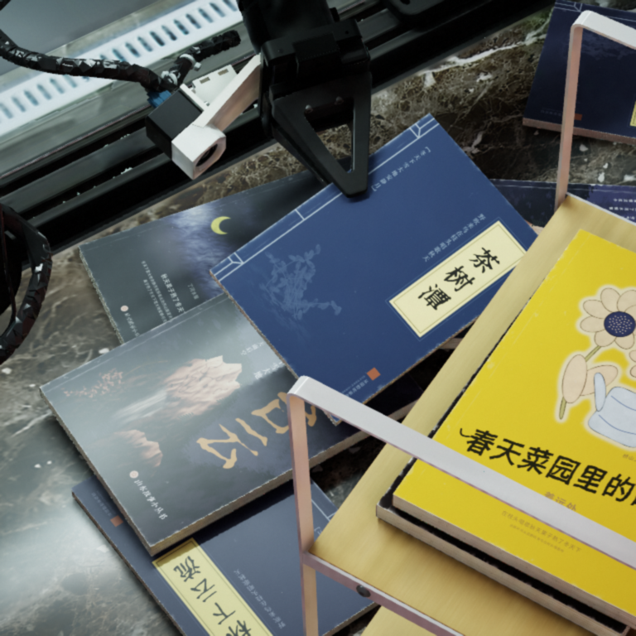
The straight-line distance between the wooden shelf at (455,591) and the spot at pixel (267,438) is 0.31 m.
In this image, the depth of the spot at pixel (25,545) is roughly 1.37 m.
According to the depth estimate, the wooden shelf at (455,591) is 1.10 m from the camera.
